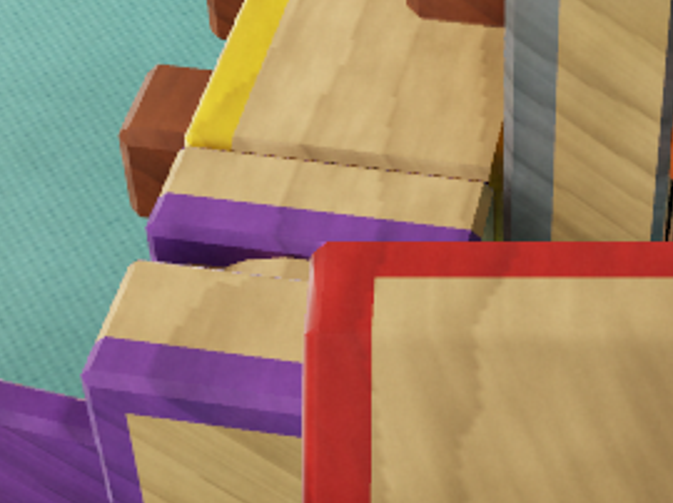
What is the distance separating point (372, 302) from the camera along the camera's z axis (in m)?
0.112

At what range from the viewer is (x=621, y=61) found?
0.171 m

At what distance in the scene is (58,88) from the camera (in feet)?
0.977

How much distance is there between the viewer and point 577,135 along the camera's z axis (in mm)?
179

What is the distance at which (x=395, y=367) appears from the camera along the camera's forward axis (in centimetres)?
11.0

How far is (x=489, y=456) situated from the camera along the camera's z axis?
0.109 meters

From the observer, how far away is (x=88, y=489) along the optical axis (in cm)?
18.1

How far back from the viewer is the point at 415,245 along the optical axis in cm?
11.5

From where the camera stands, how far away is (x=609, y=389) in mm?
109
